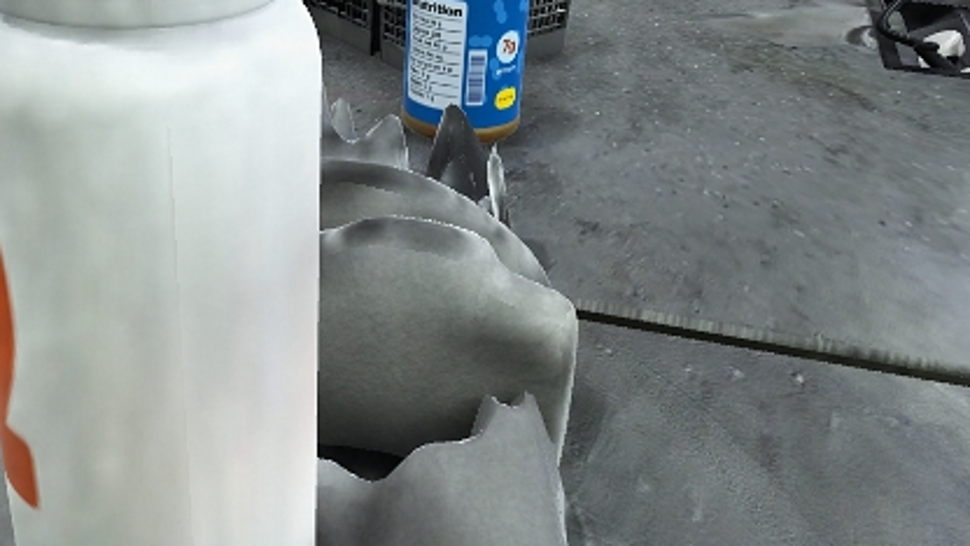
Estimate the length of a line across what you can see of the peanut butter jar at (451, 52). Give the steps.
Physical size ≈ 7.2 cm
Opposite edges: (406, 50), (524, 57)
Size in pixels = √((524 - 406)² + (57 - 50)²) = 118 px
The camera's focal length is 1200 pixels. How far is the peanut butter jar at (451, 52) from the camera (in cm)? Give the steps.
Depth = focal length × physical size / size in pixels = 1200 × 7.2 / 118 = 73.2 cm
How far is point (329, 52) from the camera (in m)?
0.892
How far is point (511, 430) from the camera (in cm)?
39.7
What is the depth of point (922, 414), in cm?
51.9
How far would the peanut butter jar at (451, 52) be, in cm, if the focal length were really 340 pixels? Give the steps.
Depth = focal length × physical size / size in pixels = 340 × 7.2 / 118 = 20.7 cm
